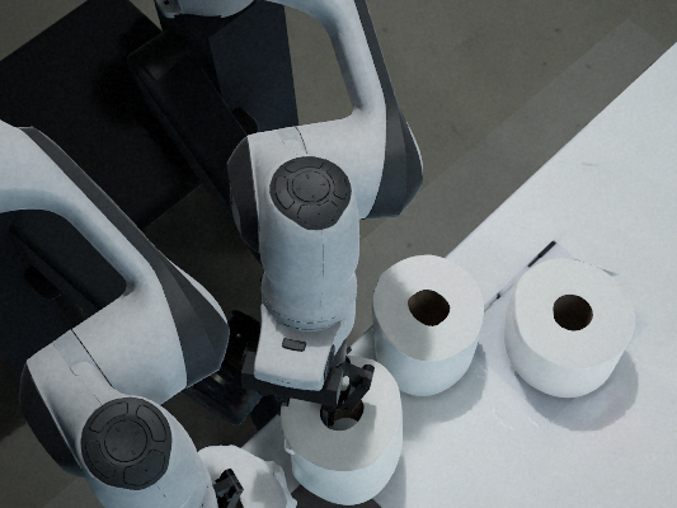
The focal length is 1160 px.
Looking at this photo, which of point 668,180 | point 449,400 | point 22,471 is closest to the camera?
point 449,400

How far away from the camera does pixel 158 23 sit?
249.9 centimetres

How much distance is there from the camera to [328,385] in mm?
1050

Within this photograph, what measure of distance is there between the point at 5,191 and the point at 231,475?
37.1cm

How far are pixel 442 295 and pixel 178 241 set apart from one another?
3.534ft

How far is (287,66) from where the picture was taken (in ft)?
6.21

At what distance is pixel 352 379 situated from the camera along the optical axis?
115.3cm

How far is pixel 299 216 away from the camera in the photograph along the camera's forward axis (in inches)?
37.65

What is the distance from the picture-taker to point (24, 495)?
6.775 ft

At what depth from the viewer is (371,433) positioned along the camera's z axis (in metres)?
1.19

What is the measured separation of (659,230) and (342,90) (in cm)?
110.4

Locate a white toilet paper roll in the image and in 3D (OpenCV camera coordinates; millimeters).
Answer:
(417,367), at (87, 125, 1271)

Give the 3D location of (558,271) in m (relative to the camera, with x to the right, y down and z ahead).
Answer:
(0.246, 0.019, 1.292)

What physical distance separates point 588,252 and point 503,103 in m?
1.02

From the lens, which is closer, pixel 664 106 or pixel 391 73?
pixel 664 106

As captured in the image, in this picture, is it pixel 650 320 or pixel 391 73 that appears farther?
pixel 391 73

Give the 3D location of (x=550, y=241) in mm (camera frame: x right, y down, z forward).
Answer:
(261, -15, 1422)

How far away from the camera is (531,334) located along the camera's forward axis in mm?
1261
